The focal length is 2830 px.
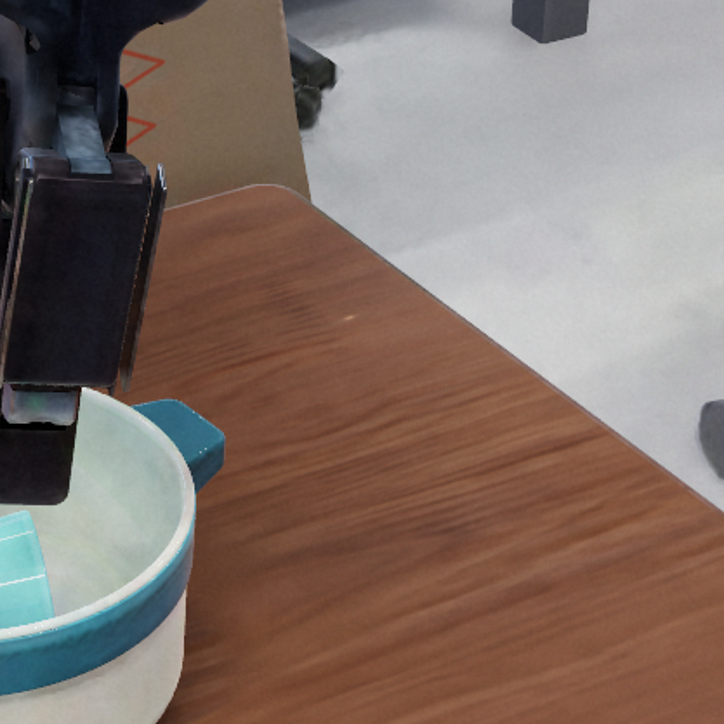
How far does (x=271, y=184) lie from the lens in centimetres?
100.8

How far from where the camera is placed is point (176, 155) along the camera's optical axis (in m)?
1.028

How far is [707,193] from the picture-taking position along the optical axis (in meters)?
2.663

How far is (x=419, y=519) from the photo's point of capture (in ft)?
2.729

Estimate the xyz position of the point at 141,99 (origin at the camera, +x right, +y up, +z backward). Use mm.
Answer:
(-79, 94, -1013)

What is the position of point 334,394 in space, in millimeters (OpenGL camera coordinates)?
(-9, -10, -889)

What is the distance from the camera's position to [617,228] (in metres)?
2.599

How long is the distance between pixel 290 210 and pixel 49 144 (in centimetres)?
35.0

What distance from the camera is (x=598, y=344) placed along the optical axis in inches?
95.30

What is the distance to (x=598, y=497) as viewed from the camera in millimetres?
846

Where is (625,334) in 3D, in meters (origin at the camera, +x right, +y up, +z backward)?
(0.226, 0.024, -2.437)

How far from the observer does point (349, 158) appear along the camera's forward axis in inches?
106.20

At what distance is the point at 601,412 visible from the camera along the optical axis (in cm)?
232.8
